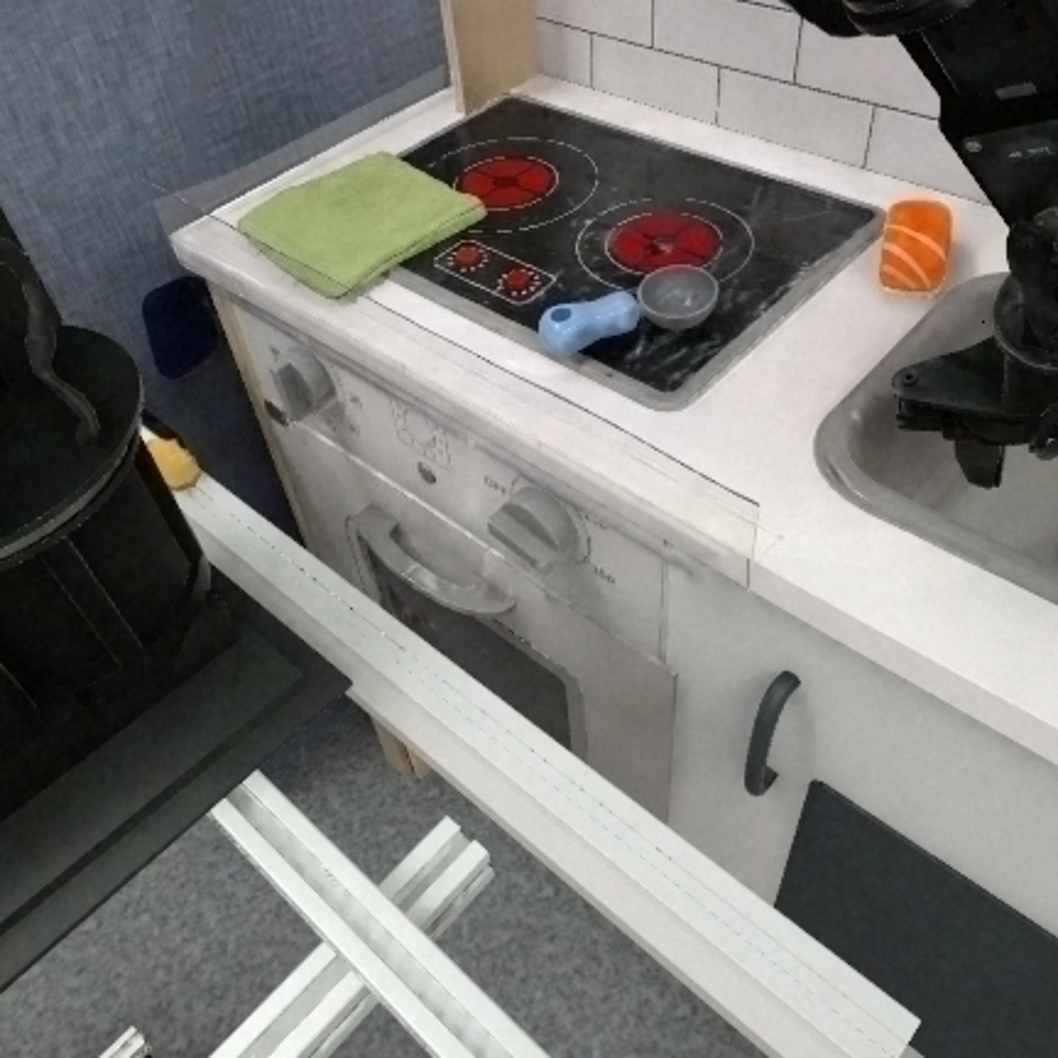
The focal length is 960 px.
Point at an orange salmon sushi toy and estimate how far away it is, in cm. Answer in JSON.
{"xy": [914, 233], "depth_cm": 44.6}
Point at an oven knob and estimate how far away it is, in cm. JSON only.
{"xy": [292, 368], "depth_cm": 53.9}
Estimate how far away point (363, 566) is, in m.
0.688
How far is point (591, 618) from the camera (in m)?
0.495
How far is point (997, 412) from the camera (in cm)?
32.6
